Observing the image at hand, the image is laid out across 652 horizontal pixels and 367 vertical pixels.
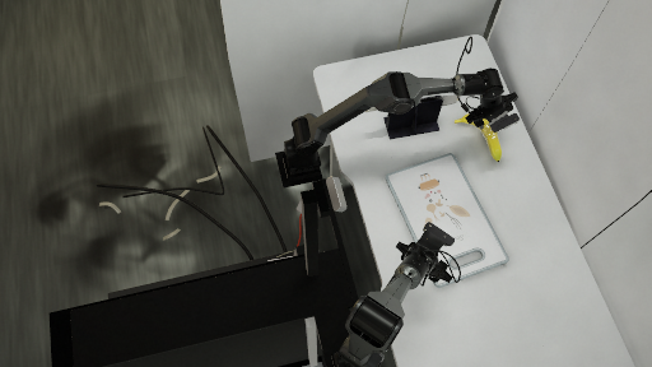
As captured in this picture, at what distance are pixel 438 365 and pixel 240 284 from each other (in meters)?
0.566

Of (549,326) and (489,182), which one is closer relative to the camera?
(549,326)

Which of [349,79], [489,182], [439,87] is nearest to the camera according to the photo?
[439,87]

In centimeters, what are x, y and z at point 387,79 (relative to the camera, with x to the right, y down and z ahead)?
(15.6, -26.2, 157.5)

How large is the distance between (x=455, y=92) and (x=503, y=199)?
39.5 cm

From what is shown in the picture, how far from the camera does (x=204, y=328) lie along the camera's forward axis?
1.644 meters

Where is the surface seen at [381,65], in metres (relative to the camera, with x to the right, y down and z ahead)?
(0.180, -0.383, 2.027)

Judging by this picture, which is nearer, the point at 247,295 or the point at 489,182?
the point at 247,295

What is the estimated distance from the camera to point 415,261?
1.320 metres

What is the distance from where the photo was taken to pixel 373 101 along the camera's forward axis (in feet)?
5.155

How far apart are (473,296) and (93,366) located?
1.012 meters

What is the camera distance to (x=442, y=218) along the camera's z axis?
177.5 centimetres

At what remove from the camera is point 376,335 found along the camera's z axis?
117.1 cm

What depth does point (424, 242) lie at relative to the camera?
58.79 inches

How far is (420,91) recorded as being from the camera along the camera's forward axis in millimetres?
1569

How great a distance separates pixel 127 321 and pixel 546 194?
4.036 ft

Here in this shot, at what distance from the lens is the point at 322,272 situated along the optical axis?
5.625ft

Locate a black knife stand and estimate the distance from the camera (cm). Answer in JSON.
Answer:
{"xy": [417, 116], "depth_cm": 185.2}
